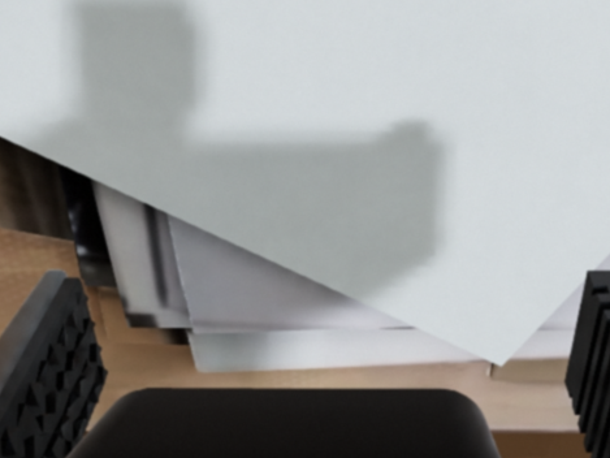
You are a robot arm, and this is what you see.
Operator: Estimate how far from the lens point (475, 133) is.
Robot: It's roughly 20.4 centimeters from the lens.
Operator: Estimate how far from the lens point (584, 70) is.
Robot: It's roughly 19.2 centimeters from the lens.
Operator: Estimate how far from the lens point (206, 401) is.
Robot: It's roughly 4.5 centimeters from the lens.
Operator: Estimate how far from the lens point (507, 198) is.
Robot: It's roughly 21.4 centimeters from the lens.
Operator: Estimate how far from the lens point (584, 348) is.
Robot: It's roughly 11.6 centimeters from the lens.
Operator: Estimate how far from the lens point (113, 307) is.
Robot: It's roughly 29.7 centimeters from the lens.
